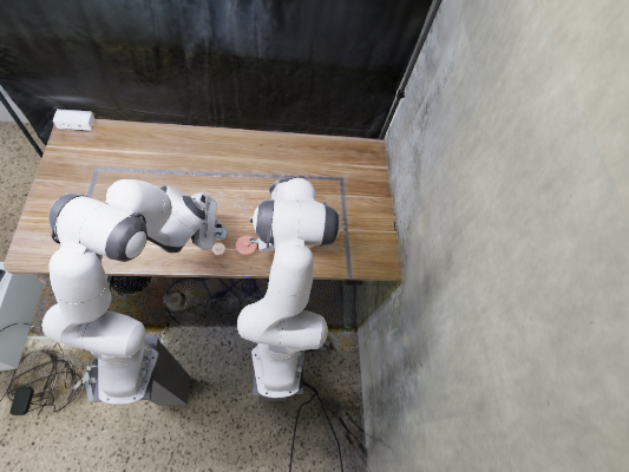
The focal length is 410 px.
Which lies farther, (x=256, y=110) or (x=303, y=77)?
(x=256, y=110)

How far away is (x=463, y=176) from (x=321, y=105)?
0.826 m

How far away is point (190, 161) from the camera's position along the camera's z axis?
1834 millimetres

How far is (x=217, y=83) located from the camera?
169.4 centimetres

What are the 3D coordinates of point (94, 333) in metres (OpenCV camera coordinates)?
(-0.557, 0.248, 1.079)

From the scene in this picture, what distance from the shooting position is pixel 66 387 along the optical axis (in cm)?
215.0

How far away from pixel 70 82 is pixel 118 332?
1.112 metres

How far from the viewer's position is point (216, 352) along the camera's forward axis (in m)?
2.311

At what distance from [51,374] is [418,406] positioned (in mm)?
1848

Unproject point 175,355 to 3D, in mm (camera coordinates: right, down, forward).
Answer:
(-751, 649, 2279)

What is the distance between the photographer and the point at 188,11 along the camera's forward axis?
1404mm

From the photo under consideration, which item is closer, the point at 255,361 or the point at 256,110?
the point at 255,361

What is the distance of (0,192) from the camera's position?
8.549 feet

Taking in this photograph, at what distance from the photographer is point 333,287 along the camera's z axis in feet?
8.426

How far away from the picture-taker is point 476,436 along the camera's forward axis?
1090 mm

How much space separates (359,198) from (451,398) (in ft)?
3.019

